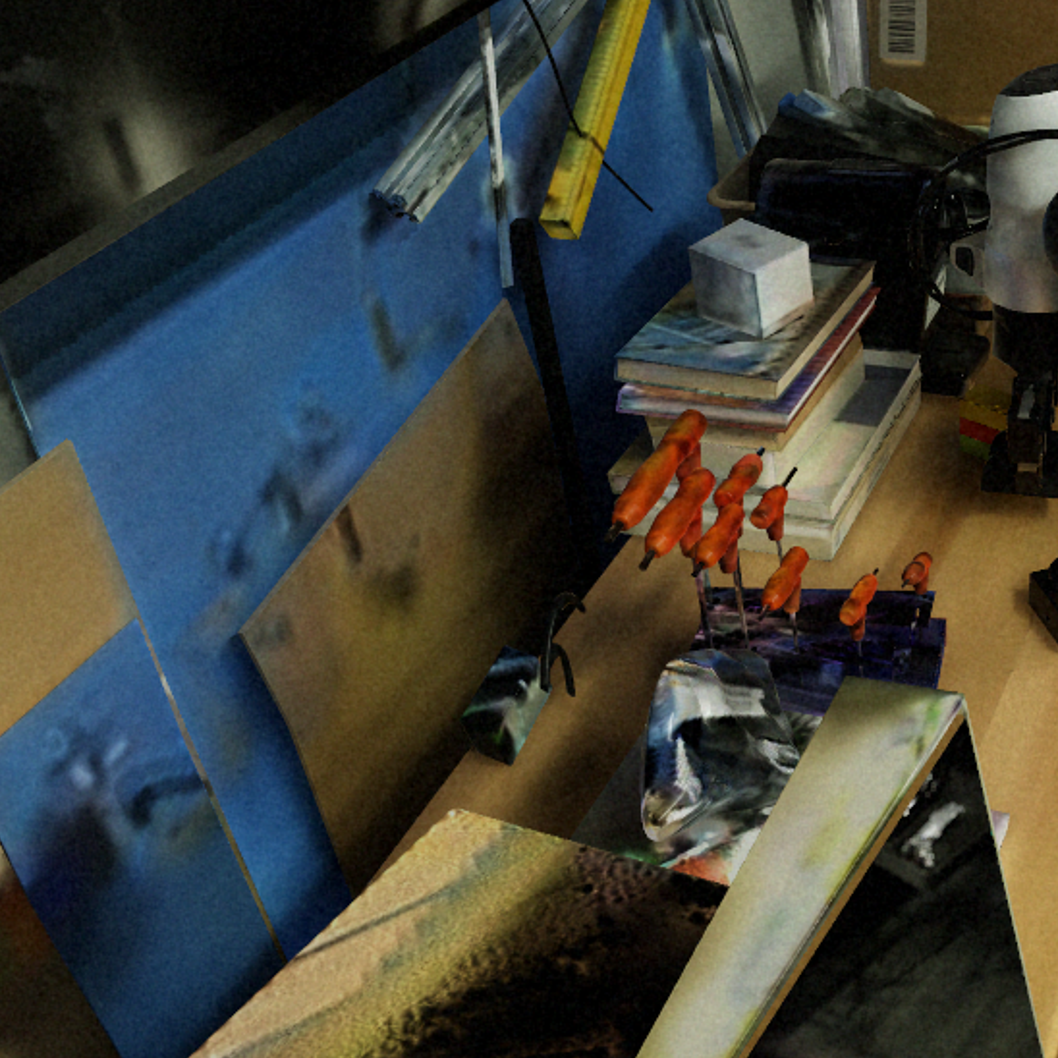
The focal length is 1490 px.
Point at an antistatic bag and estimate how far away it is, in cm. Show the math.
Location: (715, 740)
Edges: (679, 654), (728, 812)
Apparent size = √((728 - 679)² + (812 - 654)²) = 165 px
True size ≈ 11.0 cm
Depth = focal length · true size / apparent size = 1490 · 11.0 / 165 = 99.3 cm
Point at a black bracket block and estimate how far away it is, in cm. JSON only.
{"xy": [1055, 470], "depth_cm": 129.5}
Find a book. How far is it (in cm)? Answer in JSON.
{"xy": [705, 348], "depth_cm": 132.4}
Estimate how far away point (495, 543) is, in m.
1.677
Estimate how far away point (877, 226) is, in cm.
145.8
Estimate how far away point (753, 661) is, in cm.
106.3
